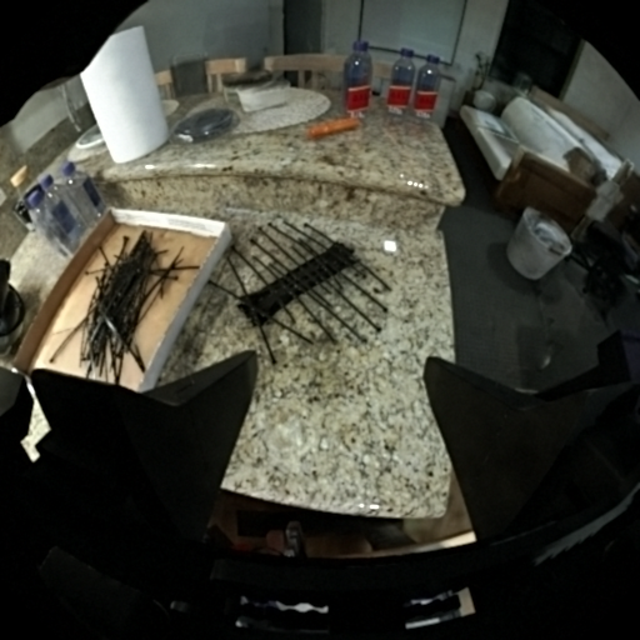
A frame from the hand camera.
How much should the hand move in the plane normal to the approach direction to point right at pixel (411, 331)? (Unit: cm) Right: 12.1cm, down: 9.5cm.
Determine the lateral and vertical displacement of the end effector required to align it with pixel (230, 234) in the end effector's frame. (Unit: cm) Left: 17.6cm, up: 4.4cm.
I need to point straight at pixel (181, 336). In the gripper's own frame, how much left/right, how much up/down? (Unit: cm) Left: 22.0cm, down: 9.7cm.
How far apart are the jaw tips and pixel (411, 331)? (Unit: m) 0.320m.
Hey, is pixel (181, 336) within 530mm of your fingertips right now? Yep.
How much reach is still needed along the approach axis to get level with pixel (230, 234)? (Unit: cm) 39.5cm.
